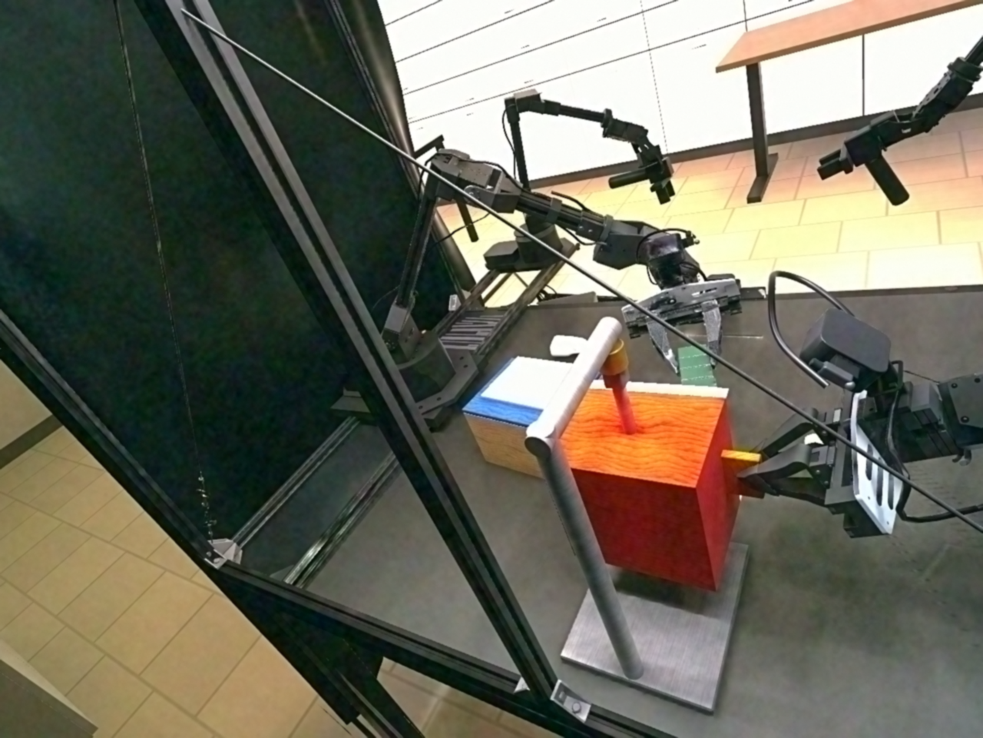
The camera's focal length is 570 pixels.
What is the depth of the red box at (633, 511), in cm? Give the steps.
Actual size ≈ 29.0 cm
Edges: (596, 672), (663, 383)
Size in pixels = √((663 − 596)² + (672 − 383)²) = 297 px
Depth = focal length × actual size ÷ size in pixels = 570 × 29.0 ÷ 297 = 55.7 cm
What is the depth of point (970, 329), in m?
0.76
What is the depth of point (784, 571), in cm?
57.9
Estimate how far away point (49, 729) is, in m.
1.53
